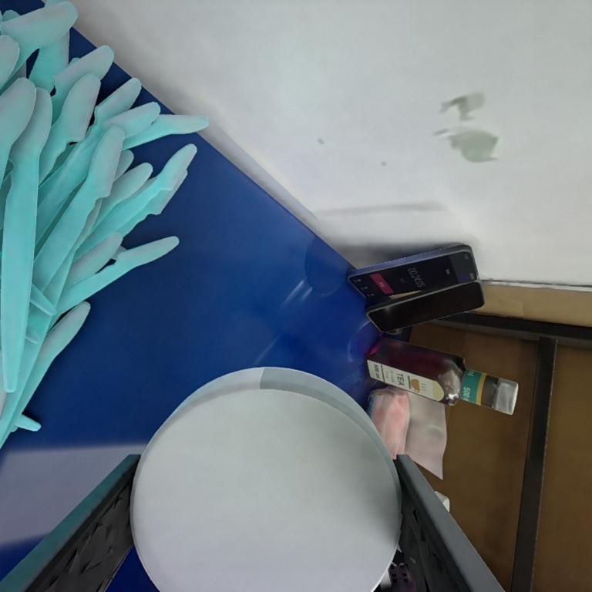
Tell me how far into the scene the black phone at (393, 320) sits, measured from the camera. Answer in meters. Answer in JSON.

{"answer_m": 0.458}

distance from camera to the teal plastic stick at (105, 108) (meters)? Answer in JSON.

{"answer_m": 0.167}

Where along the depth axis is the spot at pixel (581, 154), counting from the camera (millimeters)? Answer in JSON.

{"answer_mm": 175}

